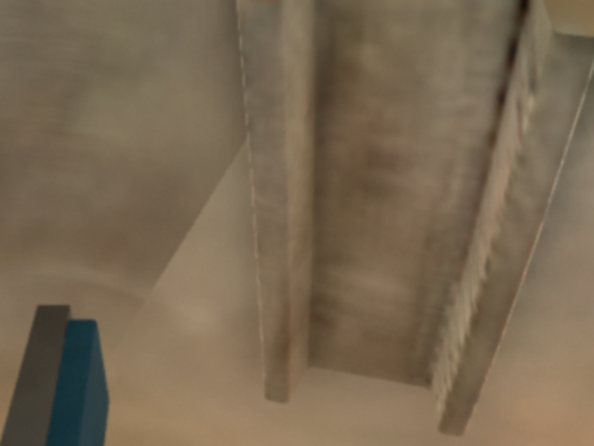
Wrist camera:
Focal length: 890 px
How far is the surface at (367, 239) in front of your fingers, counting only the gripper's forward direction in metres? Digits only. 0.015
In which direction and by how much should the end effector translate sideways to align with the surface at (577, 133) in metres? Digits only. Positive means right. 0.022
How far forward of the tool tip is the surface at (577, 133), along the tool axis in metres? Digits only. 0.014
